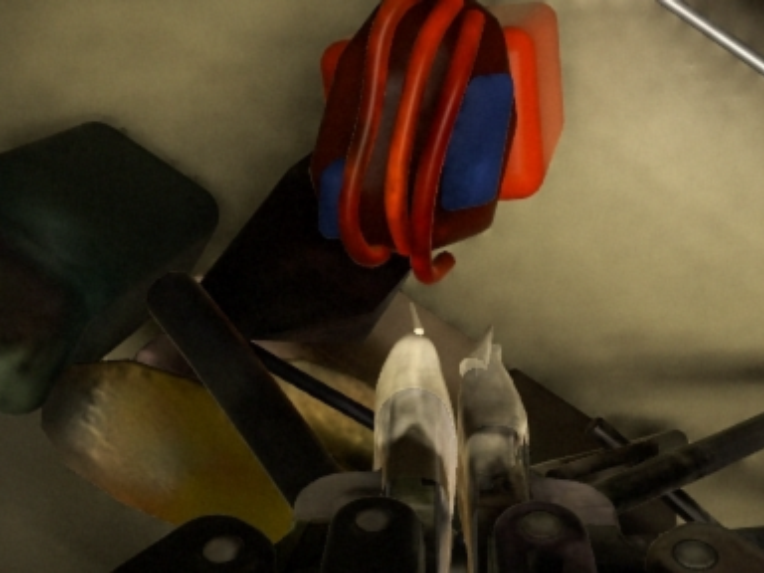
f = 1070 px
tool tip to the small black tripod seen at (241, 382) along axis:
9 cm
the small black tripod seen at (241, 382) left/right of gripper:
left
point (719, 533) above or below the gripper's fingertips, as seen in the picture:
below
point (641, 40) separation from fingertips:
28 cm
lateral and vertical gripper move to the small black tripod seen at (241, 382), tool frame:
left 6 cm, then down 6 cm
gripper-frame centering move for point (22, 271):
left 14 cm, then down 6 cm
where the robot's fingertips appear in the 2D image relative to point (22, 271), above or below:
below
